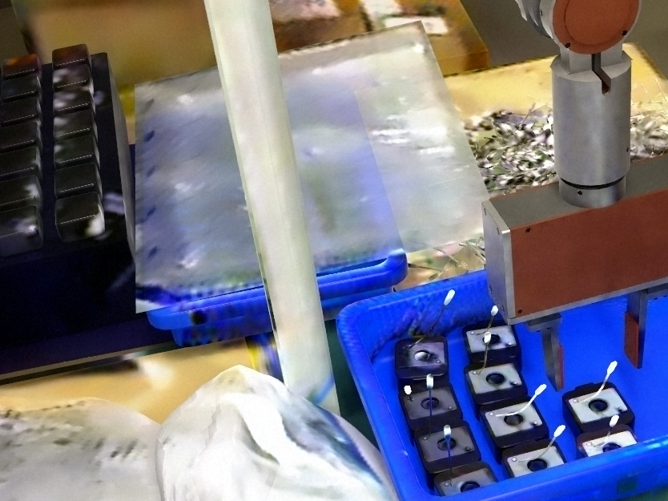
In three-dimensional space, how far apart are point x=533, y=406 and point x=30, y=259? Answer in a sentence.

As the crow flies, point x=533, y=406 to point x=30, y=259 is 48.4 cm.

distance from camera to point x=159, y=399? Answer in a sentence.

The estimated depth of point x=159, y=399 from the camera is 106.4 cm.

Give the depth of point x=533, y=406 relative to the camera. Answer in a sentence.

From the viewpoint of this photo, point x=533, y=406 is 94.7 cm away.

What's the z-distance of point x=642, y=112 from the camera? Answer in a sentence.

Seen from the camera, point x=642, y=112 lies at a depth of 125.4 cm.

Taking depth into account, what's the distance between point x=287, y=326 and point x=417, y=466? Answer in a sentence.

Measured point to point, point x=287, y=326 and point x=417, y=466 are 15.4 cm apart.

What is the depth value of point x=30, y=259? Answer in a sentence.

The depth at point x=30, y=259 is 111.4 cm.

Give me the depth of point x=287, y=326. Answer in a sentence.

In this image, the depth of point x=287, y=326 is roughly 94.5 cm.

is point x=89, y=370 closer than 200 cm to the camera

Yes.

